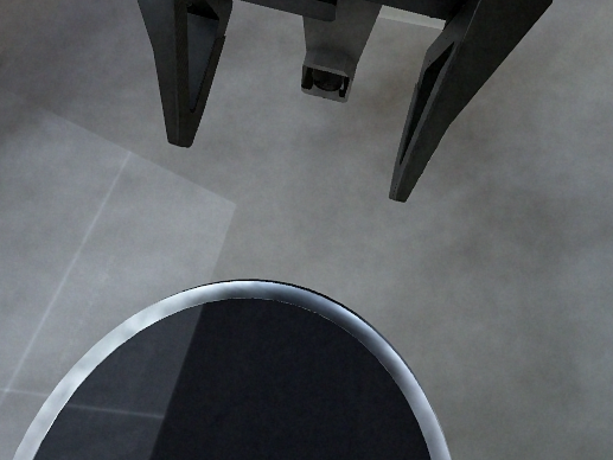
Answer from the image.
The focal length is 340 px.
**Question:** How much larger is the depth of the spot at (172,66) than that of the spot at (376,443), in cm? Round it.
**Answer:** My estimate is 7 cm.

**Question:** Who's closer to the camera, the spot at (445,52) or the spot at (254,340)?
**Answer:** the spot at (254,340)

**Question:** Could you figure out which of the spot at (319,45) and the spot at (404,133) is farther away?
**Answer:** The spot at (319,45), by depth.

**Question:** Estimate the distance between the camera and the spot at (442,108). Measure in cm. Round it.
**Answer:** It's about 12 cm away.

